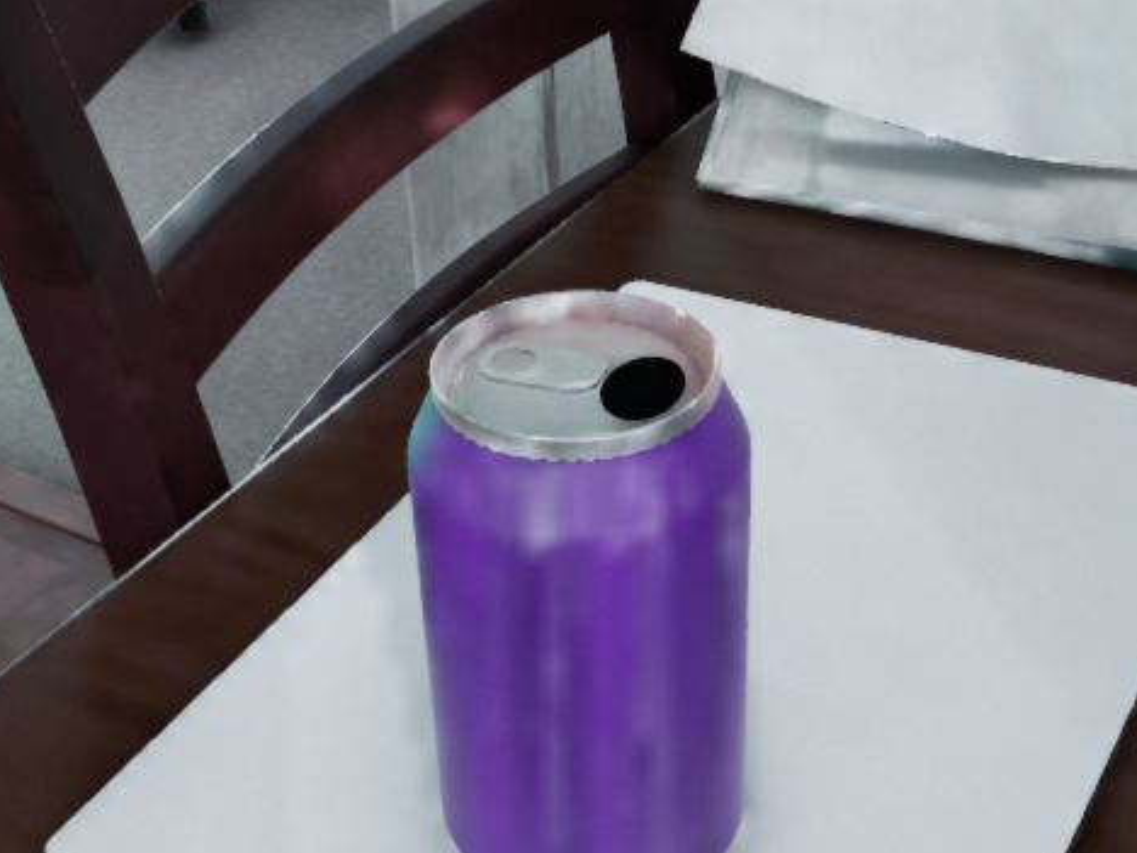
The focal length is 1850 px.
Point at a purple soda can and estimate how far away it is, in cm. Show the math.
Pixel: (530, 543)
Edges: (420, 603), (747, 603)
Apparent size = 747 - 420 = 327 px
True size ≈ 6.3 cm
Depth = focal length · true size / apparent size = 1850 · 6.3 / 327 = 35.6 cm
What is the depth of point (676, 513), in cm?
33.1
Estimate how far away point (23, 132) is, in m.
0.504
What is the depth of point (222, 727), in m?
0.452
